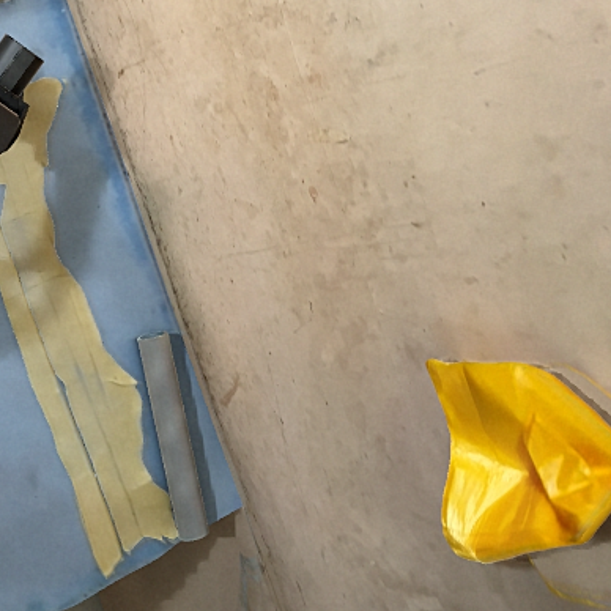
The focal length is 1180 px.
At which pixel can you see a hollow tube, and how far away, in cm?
(194, 528), 174.8 cm

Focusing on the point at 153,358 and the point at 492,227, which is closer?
the point at 492,227

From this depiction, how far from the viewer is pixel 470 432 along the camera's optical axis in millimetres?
1269

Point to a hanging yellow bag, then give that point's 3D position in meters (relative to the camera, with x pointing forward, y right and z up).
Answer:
(518, 503), at (1.185, 0.210, -0.194)

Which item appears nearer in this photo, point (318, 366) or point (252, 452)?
point (318, 366)

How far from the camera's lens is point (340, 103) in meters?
1.30

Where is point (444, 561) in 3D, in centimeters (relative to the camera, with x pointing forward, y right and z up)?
(147.2, 17.0, -31.2)

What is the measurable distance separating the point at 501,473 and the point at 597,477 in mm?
159

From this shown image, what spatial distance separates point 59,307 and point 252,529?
0.47 metres

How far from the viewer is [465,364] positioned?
121.8cm

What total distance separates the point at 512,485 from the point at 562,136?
36.7cm

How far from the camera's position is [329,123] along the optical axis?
1324 millimetres

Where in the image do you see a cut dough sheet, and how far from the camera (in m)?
(24, 218), 1.658 m

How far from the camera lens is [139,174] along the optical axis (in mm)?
1724

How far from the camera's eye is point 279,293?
1.54 m

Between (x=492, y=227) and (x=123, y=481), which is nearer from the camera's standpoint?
(x=492, y=227)

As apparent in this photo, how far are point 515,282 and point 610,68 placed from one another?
0.27 metres

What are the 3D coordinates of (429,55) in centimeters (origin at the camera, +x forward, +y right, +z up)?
(116.4, 12.2, 24.7)

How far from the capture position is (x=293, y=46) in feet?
4.34

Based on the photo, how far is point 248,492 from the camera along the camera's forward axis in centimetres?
181.7
